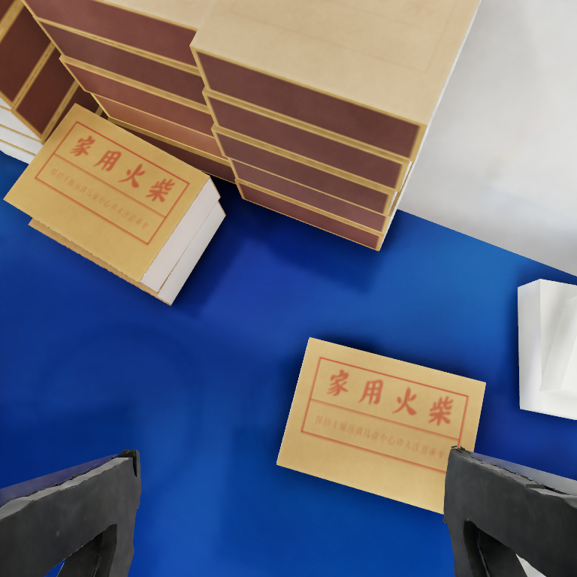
**Question:** The spot at pixel column 413, row 61 — depth?
**Answer:** 9.3 cm

**Question:** Is the gap between the camera and the white tray seen at column 542, row 296 smaller than 10 cm? Reply YES or NO.
**Answer:** NO

**Question:** How much further away from here is the spot at pixel column 359, row 378 than the spot at pixel column 339, row 52?
**Answer:** 4.1 cm

**Question:** What's the length of the vector from the tan matchbox seen at column 363, row 440 to the white tray seen at column 542, row 296?
**Answer:** 6.5 cm

**Question:** So how much further back is the spot at pixel column 415, row 355 than the spot at pixel column 370, row 76, then?
**Answer:** 5.8 cm

**Question:** The tan matchbox seen at column 363, row 440 vs the spot at pixel column 107, row 113: is the first one farther from the camera? Reply YES or NO.
**Answer:** NO

